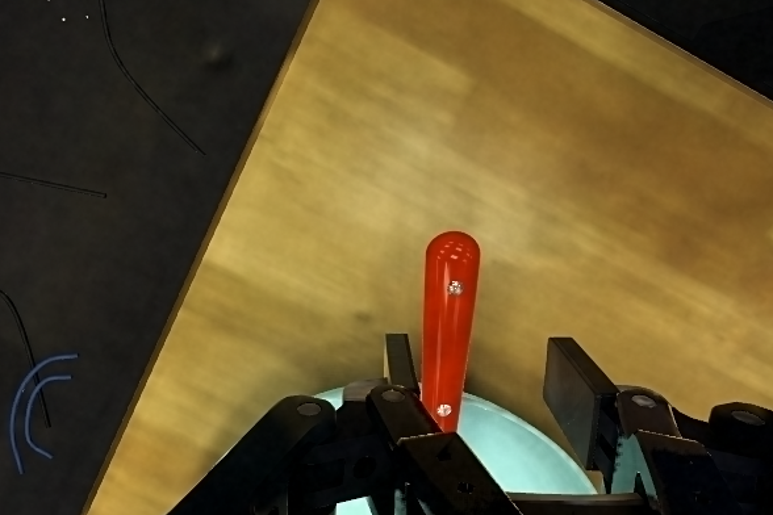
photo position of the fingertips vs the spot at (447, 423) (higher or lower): Higher
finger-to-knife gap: 1.3 cm
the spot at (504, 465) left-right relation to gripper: Right
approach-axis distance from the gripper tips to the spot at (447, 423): 1.8 cm
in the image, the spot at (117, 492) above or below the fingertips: Below
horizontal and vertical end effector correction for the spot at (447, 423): Left 0.4 cm; down 3.4 cm
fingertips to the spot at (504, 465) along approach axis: 4.6 cm
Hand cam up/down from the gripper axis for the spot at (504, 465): Down
